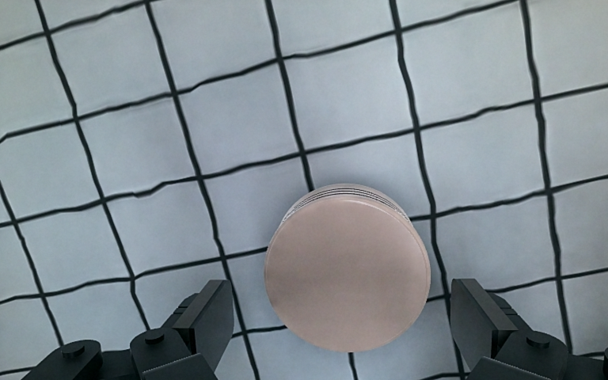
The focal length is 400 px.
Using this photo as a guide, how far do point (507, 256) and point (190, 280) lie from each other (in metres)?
0.141

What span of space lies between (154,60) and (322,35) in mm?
71

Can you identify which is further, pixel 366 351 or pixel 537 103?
pixel 366 351

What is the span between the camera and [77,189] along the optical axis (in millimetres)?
182

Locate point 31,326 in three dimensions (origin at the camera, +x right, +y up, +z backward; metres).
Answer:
(-0.137, -0.069, -0.200)

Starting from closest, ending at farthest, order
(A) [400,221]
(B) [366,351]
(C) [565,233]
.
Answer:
(A) [400,221], (C) [565,233], (B) [366,351]

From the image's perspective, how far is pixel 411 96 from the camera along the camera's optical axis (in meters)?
0.159

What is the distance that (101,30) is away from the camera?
167 mm

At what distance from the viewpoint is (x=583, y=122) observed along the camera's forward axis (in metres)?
0.155

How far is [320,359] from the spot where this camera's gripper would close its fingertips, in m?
0.056

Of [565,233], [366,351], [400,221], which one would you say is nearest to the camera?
[400,221]

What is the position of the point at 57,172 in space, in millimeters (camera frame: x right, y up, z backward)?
(-113, 8, -182)

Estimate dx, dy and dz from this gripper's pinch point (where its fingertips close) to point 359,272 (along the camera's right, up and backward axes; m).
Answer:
(0.007, 0.010, 0.000)

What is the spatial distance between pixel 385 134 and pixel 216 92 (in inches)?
2.86

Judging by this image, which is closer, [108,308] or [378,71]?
[378,71]

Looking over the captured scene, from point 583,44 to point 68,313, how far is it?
0.832ft

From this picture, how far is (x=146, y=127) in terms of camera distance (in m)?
0.173

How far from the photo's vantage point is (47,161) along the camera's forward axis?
18.1 cm

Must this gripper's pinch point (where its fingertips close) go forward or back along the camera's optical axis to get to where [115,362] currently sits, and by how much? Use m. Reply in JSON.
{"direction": "back", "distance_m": 0.046}

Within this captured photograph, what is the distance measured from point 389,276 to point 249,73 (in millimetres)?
98

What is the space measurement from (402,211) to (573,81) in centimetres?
8.1

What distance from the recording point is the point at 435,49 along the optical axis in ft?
0.510

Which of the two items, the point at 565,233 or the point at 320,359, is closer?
the point at 565,233

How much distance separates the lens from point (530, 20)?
15.0 cm

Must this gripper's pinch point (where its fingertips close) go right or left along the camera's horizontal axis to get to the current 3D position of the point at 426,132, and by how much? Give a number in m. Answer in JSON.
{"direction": "right", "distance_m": 0.037}

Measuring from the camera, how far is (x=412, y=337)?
0.181m

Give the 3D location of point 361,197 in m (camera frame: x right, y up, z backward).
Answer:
(0.021, -0.003, -0.144)
